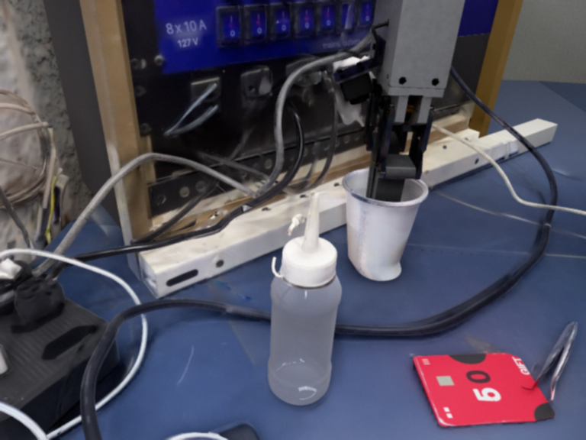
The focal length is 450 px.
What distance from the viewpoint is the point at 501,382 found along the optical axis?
1.074ft

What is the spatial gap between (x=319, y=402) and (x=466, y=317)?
152mm

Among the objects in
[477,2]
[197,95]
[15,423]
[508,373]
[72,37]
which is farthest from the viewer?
[477,2]

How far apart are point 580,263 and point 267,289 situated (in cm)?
32.5

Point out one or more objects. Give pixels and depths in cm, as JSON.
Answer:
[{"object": "red card", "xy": [474, 392], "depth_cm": 32.0}, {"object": "clear squeeze bottle", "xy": [307, 362], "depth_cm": 28.6}, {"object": "black cable", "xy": [101, 353], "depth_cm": 26.2}, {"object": "white cable", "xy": [59, 256], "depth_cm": 30.6}, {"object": "white disposable cup", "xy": [368, 235], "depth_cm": 40.2}]

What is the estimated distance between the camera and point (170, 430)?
290mm

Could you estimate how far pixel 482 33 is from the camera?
615 millimetres

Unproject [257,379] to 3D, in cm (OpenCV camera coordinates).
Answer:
(-2.6, 11.5, 32.7)

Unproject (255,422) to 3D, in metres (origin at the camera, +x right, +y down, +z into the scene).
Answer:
(-0.025, 0.132, 0.298)

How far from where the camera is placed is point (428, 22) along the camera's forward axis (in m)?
0.296

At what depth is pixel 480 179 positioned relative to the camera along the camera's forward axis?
2.075 ft

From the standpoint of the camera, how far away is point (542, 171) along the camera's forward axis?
26.22 inches

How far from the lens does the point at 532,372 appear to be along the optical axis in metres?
0.343

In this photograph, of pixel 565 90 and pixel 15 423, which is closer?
pixel 15 423

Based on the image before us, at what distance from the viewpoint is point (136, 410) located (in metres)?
0.301

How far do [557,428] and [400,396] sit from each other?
0.338ft

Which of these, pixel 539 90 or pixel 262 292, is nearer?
pixel 262 292

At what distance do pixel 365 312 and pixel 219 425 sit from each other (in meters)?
0.157
